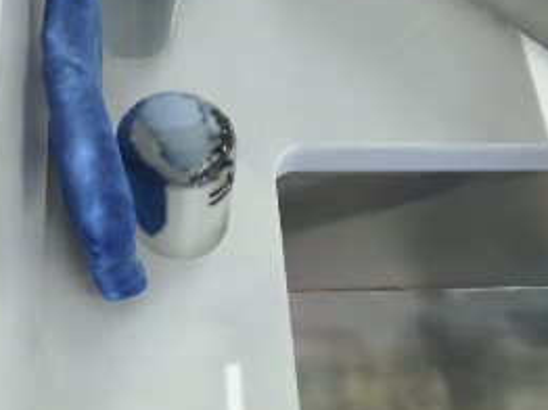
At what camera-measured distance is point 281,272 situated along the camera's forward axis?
26.6 cm

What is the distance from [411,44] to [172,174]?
156 mm

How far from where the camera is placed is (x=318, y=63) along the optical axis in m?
0.315

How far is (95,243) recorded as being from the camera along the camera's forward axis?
19.3 centimetres

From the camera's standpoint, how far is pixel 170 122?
0.731ft

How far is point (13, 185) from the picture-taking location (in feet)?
0.617

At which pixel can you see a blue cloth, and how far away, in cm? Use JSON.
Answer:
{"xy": [74, 11], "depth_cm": 21.7}

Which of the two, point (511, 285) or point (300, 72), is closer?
point (300, 72)

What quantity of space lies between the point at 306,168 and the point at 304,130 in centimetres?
2.0

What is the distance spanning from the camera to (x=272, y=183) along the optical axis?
28.3cm

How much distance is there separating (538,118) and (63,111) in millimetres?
207

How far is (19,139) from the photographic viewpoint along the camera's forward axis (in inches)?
7.91

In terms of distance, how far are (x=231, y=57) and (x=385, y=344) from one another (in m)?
0.216

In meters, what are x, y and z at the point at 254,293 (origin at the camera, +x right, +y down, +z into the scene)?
(-0.007, 0.032, 0.260)

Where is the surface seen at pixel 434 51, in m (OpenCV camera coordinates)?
(0.067, -0.065, 0.328)

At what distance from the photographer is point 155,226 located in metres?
0.239
